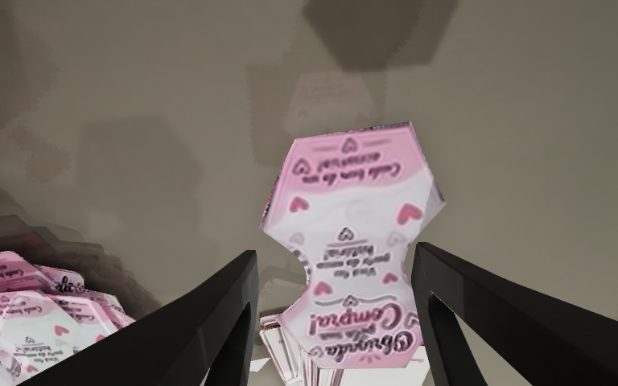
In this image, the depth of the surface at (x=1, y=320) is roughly 16.1 centimetres.
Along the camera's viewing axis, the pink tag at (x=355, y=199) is 9.5 centimetres out.
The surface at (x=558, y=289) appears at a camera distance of 17.2 centimetres.
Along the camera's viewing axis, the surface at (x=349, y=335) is 11.7 centimetres out.
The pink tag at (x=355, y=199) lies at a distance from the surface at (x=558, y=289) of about 13.8 centimetres.
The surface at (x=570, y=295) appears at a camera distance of 17.4 centimetres.
